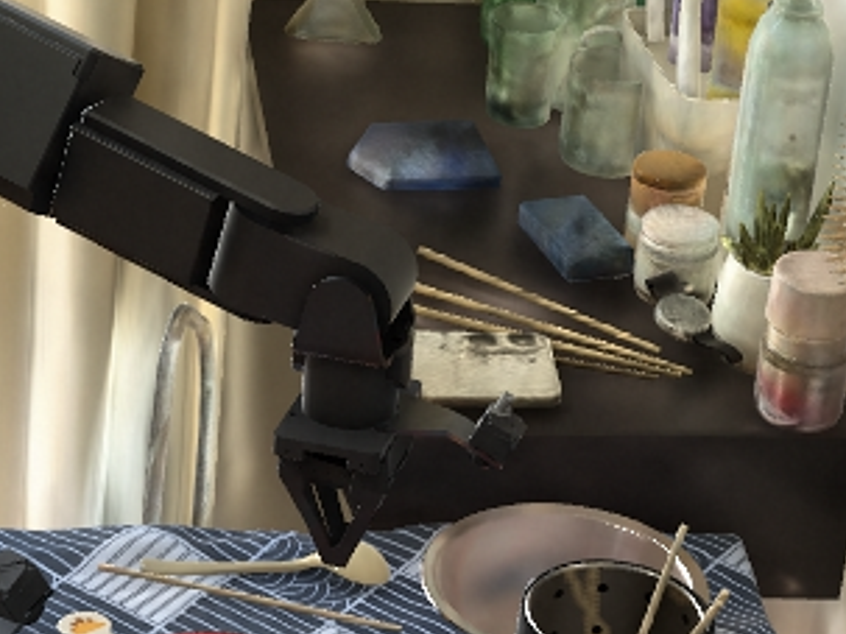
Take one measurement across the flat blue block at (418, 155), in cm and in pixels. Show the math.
True span ≈ 10.3 cm
Opposite edges: (349, 155), (490, 155)
Span in the image = 490 − 349 = 141 px
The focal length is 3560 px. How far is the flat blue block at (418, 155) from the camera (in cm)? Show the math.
Distance from the camera = focal length × true span ÷ span in the image = 3560 × 10.3 ÷ 141 = 260.1 cm
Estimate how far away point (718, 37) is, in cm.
253.6
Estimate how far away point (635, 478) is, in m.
2.331
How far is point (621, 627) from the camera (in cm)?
202.6
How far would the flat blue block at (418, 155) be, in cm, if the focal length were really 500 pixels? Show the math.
Distance from the camera = focal length × true span ÷ span in the image = 500 × 10.3 ÷ 141 = 36.5 cm
